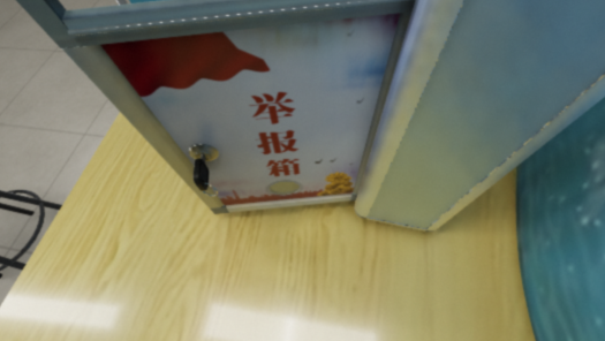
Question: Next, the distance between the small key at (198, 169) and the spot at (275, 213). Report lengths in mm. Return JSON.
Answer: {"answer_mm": 161}

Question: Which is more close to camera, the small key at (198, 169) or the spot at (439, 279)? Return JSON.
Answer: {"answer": "small key at (198, 169)"}

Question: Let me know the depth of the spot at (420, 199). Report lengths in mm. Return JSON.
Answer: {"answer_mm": 249}

